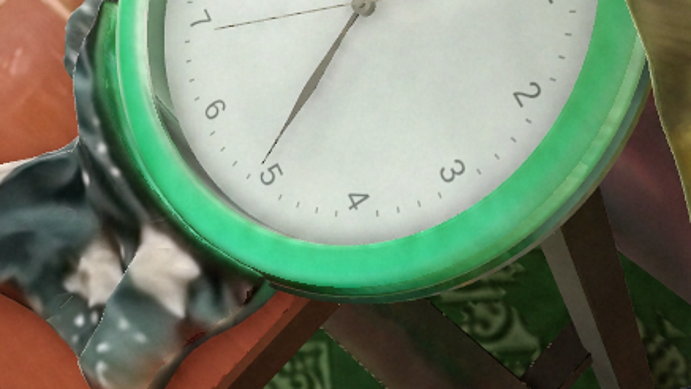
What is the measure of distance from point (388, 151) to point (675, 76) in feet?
0.455

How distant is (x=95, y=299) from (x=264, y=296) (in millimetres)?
90

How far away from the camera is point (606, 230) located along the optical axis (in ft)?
2.686

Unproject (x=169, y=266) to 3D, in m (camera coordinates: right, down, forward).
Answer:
(-0.086, 0.035, 0.561)

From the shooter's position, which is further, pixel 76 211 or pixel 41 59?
pixel 41 59

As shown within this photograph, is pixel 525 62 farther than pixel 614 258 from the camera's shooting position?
No

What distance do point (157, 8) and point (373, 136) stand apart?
0.143 meters

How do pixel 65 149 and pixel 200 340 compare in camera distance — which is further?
pixel 65 149

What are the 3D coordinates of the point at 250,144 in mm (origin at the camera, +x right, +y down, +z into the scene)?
(-47, -25, 573)

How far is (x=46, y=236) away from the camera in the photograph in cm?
58.8

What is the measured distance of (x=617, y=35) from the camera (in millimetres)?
484

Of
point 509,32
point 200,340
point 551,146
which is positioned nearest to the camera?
point 551,146

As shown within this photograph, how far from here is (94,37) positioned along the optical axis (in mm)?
595

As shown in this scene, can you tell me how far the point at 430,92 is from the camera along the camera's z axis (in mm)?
536

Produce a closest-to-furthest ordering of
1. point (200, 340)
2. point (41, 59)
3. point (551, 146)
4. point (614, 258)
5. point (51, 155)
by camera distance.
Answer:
point (551, 146), point (200, 340), point (51, 155), point (41, 59), point (614, 258)

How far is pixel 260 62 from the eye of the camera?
1.893 ft

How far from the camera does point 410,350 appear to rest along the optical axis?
1090 mm

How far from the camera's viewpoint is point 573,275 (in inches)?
33.55

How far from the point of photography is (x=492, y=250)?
0.499 metres

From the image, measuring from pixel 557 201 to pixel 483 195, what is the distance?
0.039 m

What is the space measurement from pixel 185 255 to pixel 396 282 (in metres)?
0.112

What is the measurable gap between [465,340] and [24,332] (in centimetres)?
56.5

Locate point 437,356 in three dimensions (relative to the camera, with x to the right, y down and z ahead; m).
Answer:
(0.087, 0.153, 1.081)
